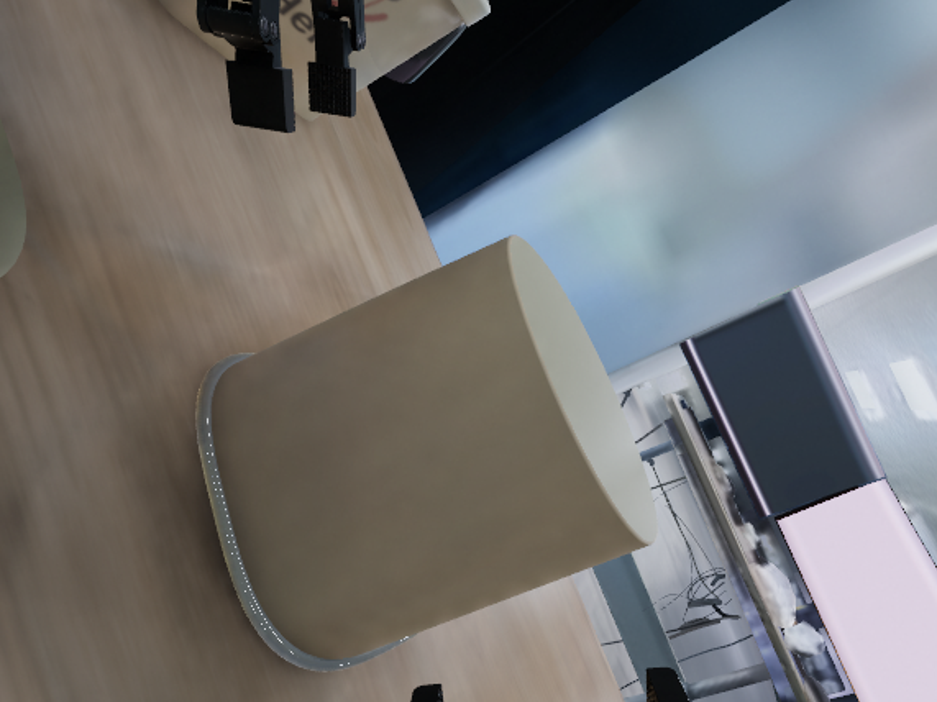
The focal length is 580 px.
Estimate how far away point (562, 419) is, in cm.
17.2
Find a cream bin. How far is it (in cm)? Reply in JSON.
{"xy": [468, 410], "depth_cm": 18.0}
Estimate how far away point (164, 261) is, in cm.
23.7
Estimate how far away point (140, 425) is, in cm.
19.6
